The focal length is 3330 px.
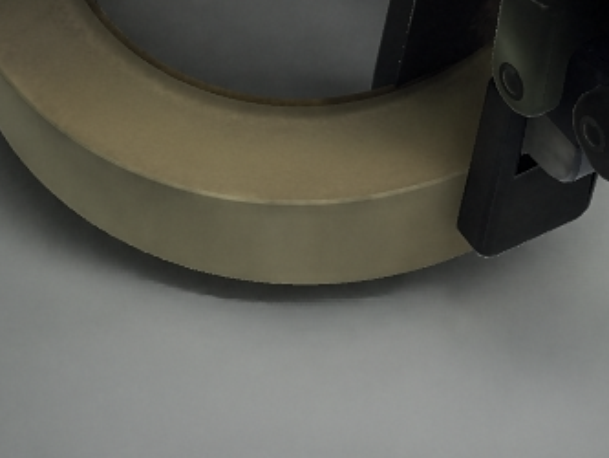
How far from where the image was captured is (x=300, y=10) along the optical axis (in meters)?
0.561

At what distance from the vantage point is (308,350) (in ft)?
1.722

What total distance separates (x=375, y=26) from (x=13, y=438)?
0.097 m

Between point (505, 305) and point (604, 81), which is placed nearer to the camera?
point (604, 81)

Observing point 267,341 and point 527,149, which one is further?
point 267,341

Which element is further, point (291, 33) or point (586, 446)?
point (291, 33)

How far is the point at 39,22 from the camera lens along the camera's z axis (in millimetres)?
521

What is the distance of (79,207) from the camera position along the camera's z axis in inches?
20.80

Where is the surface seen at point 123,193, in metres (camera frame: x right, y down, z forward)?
(-0.028, -0.006, 0.513)

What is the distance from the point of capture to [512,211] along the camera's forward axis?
50.6cm

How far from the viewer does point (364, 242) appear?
513mm

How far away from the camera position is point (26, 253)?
0.536 m

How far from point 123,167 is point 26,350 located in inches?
1.51

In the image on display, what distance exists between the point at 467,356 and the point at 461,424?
0.012m

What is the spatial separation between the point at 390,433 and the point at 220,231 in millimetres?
41

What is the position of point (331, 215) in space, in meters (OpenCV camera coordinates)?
(0.004, -0.002, 0.505)

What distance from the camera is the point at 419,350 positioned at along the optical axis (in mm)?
524
